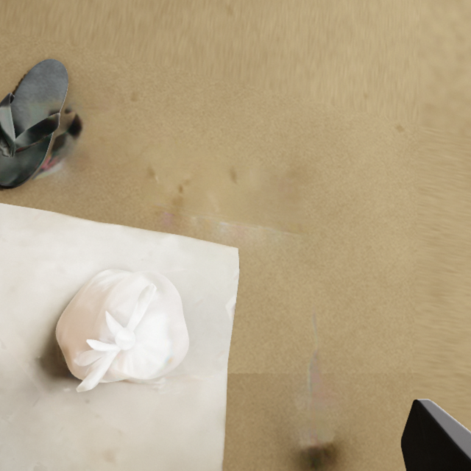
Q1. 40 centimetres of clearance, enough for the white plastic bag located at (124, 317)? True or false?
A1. true

